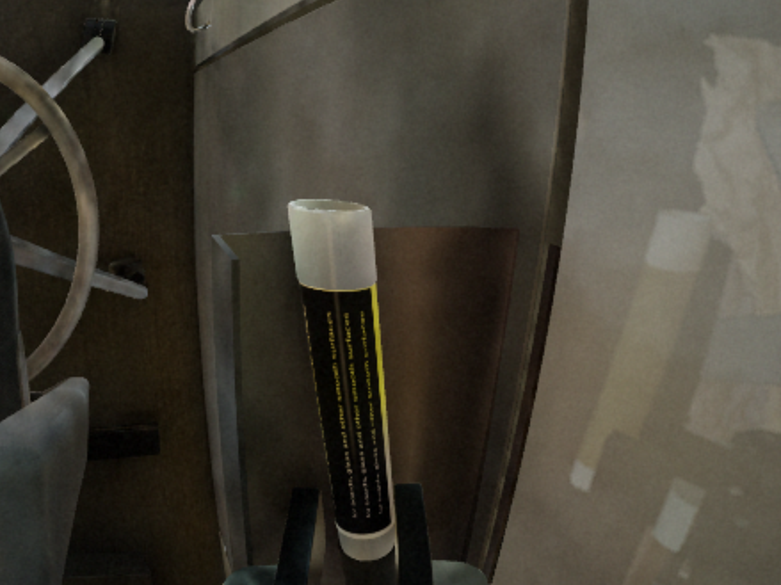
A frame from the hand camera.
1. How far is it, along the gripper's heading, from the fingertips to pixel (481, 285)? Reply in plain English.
Measured along the approach axis, the fingertips are short of pixel (481, 285) by 1.0 inches.
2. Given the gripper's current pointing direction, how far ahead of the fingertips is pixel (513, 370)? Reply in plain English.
Ignoring sideways offset, pixel (513, 370) is ahead of the fingertips along the approach axis by 0.9 inches.
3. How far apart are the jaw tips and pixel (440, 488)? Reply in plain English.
Pixel (440, 488) sits 1.4 inches from the gripper's fingertips.
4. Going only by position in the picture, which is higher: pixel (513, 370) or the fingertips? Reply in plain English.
Pixel (513, 370) is higher in the picture.
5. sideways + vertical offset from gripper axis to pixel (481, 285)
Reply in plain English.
The end effector points straight at pixel (481, 285) after shifting 1.3 inches to the right and 2.1 inches up.
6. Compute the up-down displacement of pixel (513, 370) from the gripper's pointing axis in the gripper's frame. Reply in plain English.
Measured in the wrist cam image, pixel (513, 370)'s vertical distance from the end effector's aim line is 1.2 inches up.
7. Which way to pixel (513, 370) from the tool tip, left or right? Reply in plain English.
Horizontally, pixel (513, 370) is offset from the gripper to the right.
